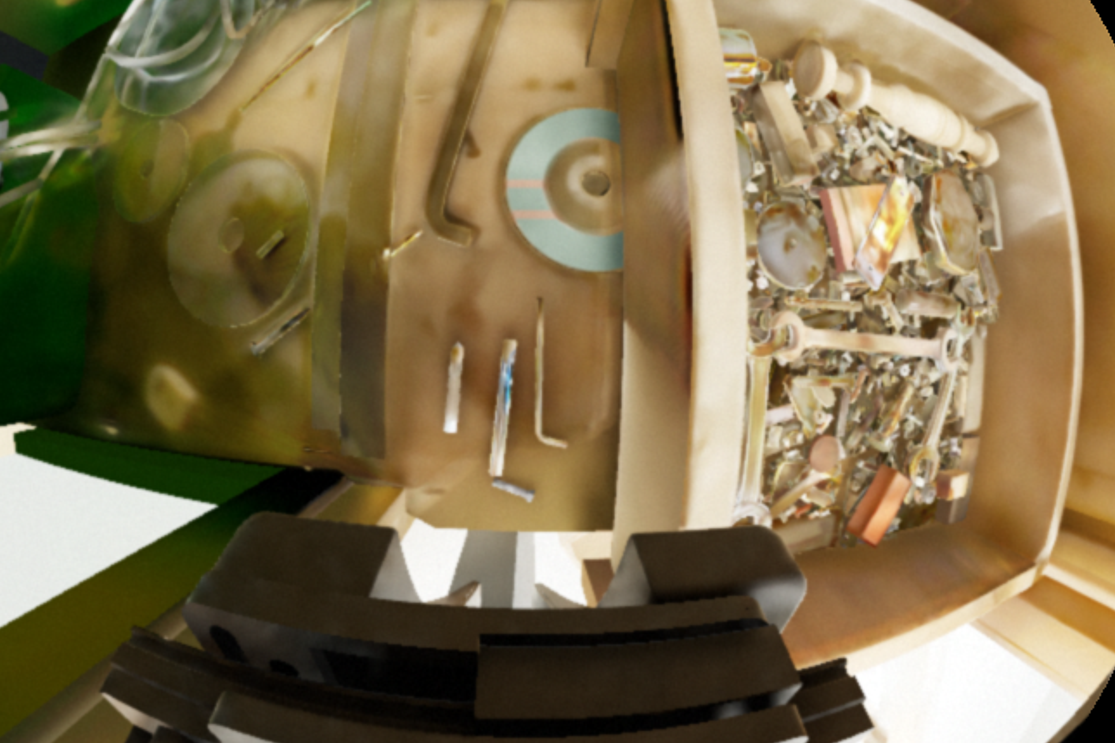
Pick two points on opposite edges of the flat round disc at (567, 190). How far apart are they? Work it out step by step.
Actual size ≈ 6.5 cm
Edge pixels: (504, 193), (621, 189)
Size in the image = sqrt((621 - 504)^2 + (193 - 189)^2) = 117 px
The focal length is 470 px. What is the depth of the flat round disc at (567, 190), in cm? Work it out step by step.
Depth = focal length * actual size / size in the image = 470 * 6.5 / 117 = 26.1 cm
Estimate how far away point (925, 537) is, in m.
0.217
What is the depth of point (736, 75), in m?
0.178
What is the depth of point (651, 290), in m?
0.181
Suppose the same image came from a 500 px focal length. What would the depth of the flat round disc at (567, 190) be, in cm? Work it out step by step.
Depth = focal length * actual size / size in the image = 500 * 6.5 / 117 = 27.8 cm
